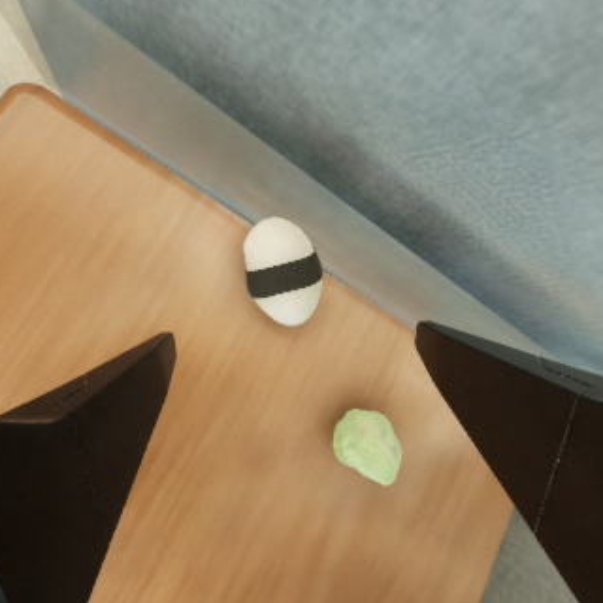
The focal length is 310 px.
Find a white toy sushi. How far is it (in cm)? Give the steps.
Location: (276, 266)
Opposite edges: (247, 235), (316, 304)
Size in the image = √((316 - 247)² + (304 - 235)²) = 98 px
Actual size ≈ 4.6 cm
Distance = focal length × actual size / size in the image = 310 × 4.6 / 98 = 14.6 cm
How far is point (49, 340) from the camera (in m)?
0.14
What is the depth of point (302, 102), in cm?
16.2
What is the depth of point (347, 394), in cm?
18.5
